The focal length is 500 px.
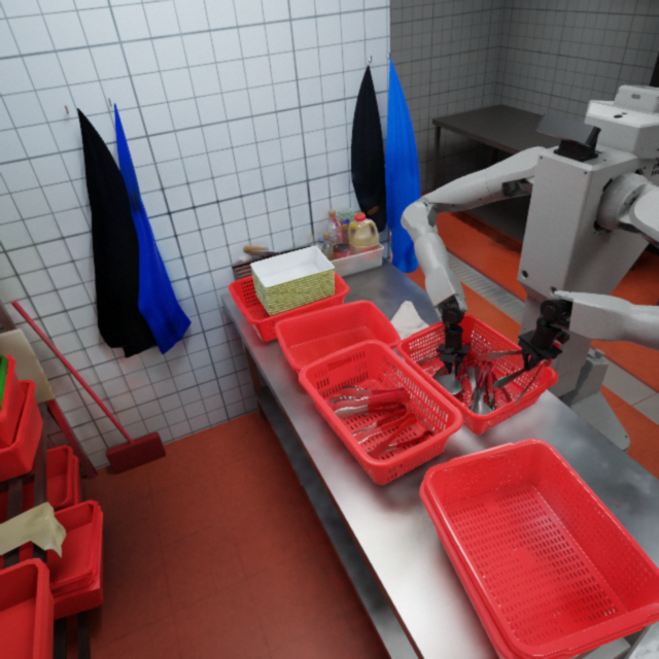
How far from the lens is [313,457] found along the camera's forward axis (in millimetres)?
1492

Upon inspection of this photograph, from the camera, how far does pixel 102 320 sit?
2.078m

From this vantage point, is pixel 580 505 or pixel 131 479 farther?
pixel 131 479

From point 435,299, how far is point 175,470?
162.4cm

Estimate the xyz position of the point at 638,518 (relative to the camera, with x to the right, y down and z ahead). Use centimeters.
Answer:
(78.3, 47.8, 125.9)

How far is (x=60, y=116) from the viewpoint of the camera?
1.689 meters

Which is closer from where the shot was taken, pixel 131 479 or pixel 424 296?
pixel 424 296

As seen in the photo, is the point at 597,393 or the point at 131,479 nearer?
the point at 597,393

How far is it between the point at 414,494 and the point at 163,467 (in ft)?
5.222

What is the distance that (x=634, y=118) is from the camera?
1.306m

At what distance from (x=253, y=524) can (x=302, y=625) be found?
48.7cm

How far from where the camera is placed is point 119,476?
2.493 metres

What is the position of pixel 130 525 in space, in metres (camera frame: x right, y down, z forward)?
(-0.907, 0.893, 2.264)

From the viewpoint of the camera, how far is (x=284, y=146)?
2063 mm

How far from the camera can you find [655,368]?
110.65 inches

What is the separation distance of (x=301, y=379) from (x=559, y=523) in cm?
79.4

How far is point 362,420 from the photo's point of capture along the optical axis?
1587 millimetres
